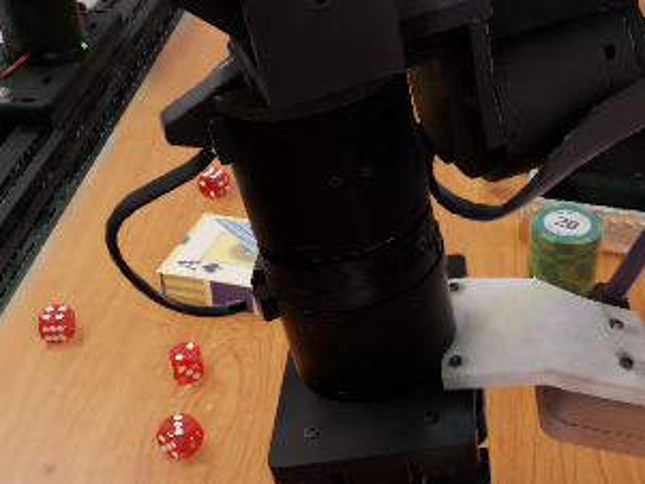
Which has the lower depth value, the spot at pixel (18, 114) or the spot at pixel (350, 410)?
spot at pixel (350, 410)
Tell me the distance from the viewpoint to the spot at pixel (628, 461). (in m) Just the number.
0.451
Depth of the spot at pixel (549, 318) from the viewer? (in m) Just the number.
0.317
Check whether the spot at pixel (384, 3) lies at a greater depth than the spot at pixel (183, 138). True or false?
false
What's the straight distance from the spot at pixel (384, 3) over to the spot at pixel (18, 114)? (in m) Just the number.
0.573
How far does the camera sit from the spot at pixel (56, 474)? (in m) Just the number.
0.469
